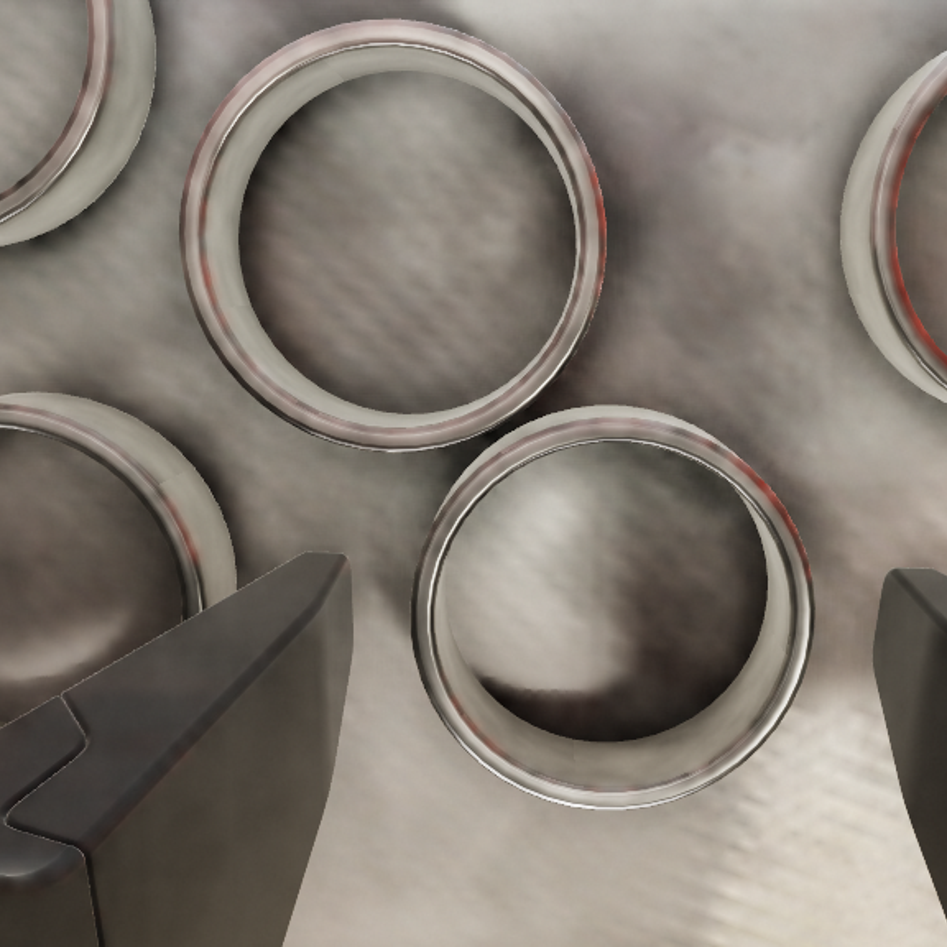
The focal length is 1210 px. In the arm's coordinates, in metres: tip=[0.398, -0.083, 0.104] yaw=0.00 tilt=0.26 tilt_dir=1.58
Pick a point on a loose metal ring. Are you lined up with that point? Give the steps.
Loose metal ring: at (122, 92)
Spot straight below the gripper: (608, 579)
Gap right in the picture ≈ -0.046 m
Gap up in the picture ≈ 0.045 m
Picture right, in the arm's axes = (cos(yaw), sin(yaw)) = (cos(0.00), sin(0.00)) = (1.000, 0.000)
Picture up, in the arm's axes = (-sin(yaw), cos(yaw)) = (0.000, 1.000)
Move = gap right * picture right + gap up * picture up = -0.046 * (1.000, 0.000) + 0.045 * (0.000, 1.000) = (-0.046, 0.045) m
Target = tip + move = (0.398, -0.083) + (-0.046, 0.045) = (0.352, -0.038) m
Distance to move = sqrt((-0.046)^2 + 0.045^2) = 0.064 m
Lined up (within 0.02 m)? 0.064 >= 0.02, so no
